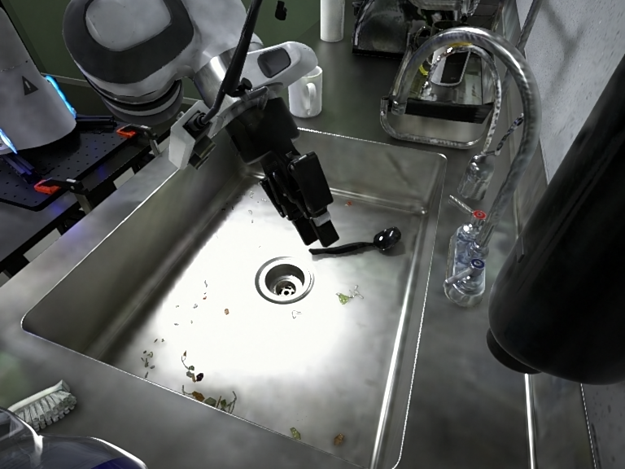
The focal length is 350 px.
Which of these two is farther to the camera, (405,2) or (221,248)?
(405,2)

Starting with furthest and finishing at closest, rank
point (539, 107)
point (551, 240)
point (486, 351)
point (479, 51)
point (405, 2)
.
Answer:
point (405, 2) > point (479, 51) > point (486, 351) > point (539, 107) > point (551, 240)

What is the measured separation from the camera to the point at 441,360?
0.45 m

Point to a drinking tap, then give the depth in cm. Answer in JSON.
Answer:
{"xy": [481, 177], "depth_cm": 62.9}

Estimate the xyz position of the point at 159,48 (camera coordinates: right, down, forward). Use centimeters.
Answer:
(-14.0, -17.0, 32.0)

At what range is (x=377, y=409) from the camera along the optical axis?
1.837ft

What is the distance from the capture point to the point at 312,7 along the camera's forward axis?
1.93 metres

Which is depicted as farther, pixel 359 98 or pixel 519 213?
pixel 359 98

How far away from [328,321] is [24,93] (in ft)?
2.35

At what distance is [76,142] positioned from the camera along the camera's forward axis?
78.3 centimetres

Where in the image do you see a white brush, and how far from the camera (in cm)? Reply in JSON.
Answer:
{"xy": [45, 399], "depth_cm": 40.0}

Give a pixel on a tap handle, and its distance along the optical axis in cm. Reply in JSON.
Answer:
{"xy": [475, 270], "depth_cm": 46.9}

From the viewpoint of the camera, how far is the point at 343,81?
105.3 centimetres

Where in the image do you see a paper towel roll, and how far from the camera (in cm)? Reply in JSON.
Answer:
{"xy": [329, 32], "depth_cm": 127.8}

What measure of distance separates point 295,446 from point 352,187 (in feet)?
2.16

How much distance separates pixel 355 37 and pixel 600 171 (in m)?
1.17

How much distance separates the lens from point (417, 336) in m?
0.47

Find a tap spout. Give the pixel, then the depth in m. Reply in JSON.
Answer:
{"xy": [513, 177], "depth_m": 0.418}

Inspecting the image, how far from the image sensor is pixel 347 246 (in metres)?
0.79

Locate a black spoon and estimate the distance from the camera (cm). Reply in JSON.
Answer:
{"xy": [384, 238], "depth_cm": 81.4}

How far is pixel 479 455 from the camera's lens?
0.37m

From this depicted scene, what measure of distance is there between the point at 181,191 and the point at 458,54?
71.5 centimetres

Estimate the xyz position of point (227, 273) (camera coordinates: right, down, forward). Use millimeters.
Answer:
(-185, 84, 760)
